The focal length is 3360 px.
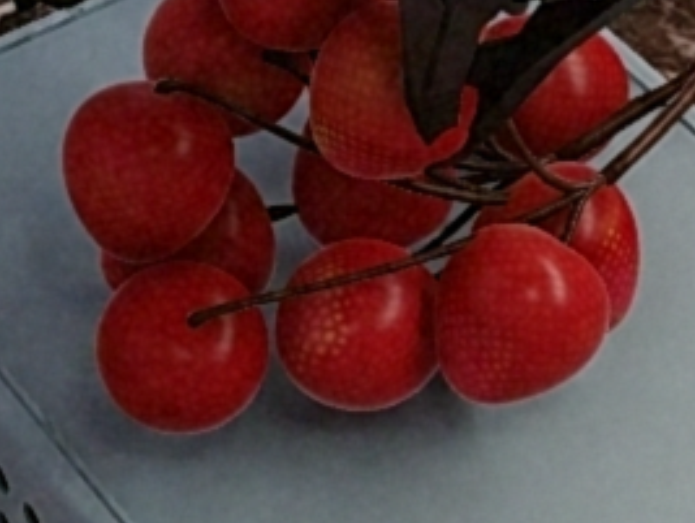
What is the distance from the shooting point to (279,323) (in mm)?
723

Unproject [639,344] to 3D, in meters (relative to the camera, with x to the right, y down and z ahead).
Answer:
(0.066, 0.019, 0.766)

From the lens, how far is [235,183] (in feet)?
2.441

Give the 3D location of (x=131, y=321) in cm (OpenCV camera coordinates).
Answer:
(-4.6, 1.3, 71.0)

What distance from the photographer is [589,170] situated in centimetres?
74.0

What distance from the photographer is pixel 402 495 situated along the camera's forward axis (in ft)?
2.413

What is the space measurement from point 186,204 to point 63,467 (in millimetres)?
73

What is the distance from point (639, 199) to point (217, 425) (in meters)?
0.136

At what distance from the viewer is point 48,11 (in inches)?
39.12

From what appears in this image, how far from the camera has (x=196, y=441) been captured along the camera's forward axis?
2.460ft

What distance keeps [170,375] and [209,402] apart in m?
0.010

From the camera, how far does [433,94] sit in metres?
0.687

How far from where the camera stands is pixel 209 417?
71.4cm

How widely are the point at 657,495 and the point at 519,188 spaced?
73 mm

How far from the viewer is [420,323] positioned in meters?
0.719

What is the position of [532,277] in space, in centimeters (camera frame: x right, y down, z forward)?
(3.9, 0.3, 70.5)

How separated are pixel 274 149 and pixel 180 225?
0.106 meters

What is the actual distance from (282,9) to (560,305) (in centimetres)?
8.6
